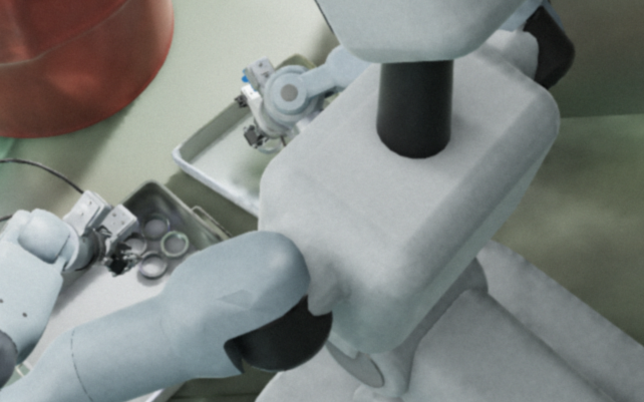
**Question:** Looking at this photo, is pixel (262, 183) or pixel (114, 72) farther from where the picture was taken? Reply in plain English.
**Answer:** pixel (114, 72)

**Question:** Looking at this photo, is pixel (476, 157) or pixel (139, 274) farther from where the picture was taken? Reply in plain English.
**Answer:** pixel (139, 274)

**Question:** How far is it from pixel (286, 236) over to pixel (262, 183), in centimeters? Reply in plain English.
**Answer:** approx 6.5 cm

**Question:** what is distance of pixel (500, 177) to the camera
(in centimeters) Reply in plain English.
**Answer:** That's 89.1 cm.

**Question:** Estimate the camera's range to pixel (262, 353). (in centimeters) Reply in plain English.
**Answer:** Pixel (262, 353) sits about 84.3 cm away.

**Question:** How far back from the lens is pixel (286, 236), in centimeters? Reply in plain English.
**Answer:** I'd estimate 85.4 cm.

